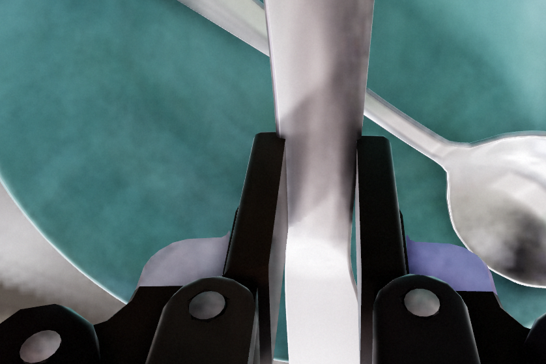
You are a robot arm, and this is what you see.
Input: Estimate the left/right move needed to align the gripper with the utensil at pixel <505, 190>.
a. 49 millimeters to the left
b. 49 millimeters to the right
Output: b. 49 millimeters to the right
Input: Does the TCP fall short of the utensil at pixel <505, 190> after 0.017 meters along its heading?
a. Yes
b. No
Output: a. Yes
